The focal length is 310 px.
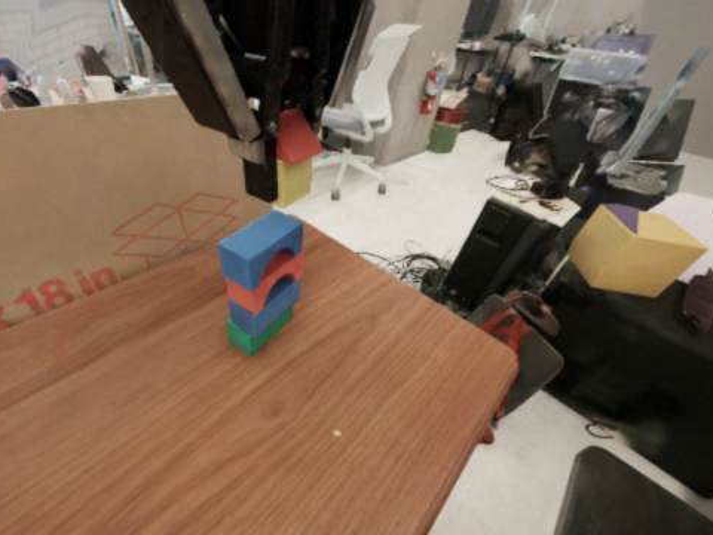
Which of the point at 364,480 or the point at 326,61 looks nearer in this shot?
the point at 326,61

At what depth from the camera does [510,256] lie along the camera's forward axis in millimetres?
1185

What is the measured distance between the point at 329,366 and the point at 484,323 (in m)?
0.950

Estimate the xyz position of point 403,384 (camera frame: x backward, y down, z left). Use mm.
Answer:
(-278, 101, -38)

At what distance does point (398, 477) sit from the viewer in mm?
221

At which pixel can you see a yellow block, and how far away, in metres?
[290, 177], 0.178 metres

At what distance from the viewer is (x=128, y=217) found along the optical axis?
0.309 m

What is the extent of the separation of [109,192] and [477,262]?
120.7 cm

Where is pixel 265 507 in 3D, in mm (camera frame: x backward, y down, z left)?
(-191, 151, 59)

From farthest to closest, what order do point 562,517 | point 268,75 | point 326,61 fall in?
point 562,517 → point 326,61 → point 268,75

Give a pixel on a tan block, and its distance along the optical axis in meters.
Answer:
(609,254), 0.988 meters

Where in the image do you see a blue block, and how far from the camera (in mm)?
(269, 314), 250 mm

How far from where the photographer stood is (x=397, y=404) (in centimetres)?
26.2

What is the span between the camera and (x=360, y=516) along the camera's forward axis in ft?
0.653

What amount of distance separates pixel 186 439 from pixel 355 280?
0.228 meters

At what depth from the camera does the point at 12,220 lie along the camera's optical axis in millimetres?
238

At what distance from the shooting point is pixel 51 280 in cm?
27.1

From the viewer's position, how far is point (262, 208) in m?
0.440

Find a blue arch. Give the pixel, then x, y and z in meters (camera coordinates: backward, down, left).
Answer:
(266, 234), at (-0.213, -0.023, 0.065)

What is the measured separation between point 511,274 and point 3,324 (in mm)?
1310

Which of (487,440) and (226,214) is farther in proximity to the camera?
(487,440)

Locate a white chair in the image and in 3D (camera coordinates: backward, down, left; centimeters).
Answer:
(369, 101), at (-193.2, -100.9, -6.0)
